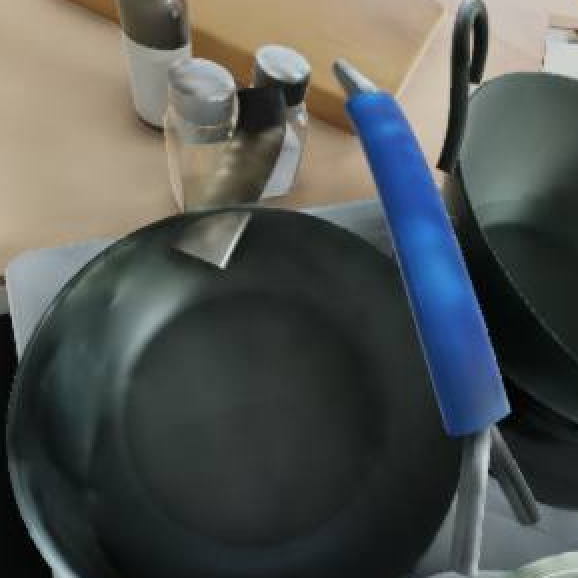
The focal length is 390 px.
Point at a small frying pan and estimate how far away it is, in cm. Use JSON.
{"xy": [235, 355], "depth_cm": 18.8}
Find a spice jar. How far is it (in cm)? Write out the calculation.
Pixel: (161, 3)
Edge pixels: (122, 29), (187, 19)
Size in pixels = sqrt((187 - 122)^2 + (29 - 19)^2) = 66 px
Physical size: about 3.8 cm
Distance = focal length * physical size / size in pixels = 390 * 3.8 / 66 = 22.5 cm
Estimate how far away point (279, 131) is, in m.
0.203
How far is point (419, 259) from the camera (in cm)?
11.6
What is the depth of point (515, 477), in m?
0.108
